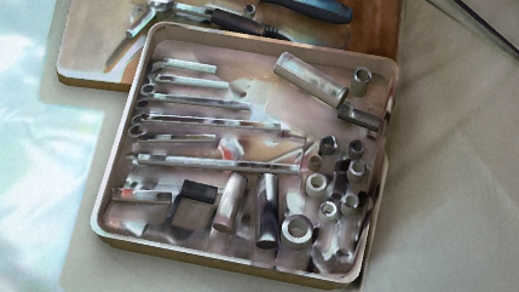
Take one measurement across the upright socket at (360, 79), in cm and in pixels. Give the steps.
Physical size ~ 4.2 cm
Edge pixels: (356, 96), (364, 66)
Apparent size = sqrt((364 - 356)**2 + (96 - 66)**2) = 31 px
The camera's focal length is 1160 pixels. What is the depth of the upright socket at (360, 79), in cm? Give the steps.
Distance from the camera = focal length * physical size / apparent size = 1160 * 4.2 / 31 = 157.2 cm
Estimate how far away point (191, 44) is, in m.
1.519
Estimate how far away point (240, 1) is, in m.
1.564
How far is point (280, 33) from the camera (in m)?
1.546
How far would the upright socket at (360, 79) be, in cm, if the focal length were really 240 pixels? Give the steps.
Distance from the camera = focal length * physical size / apparent size = 240 * 4.2 / 31 = 32.5 cm
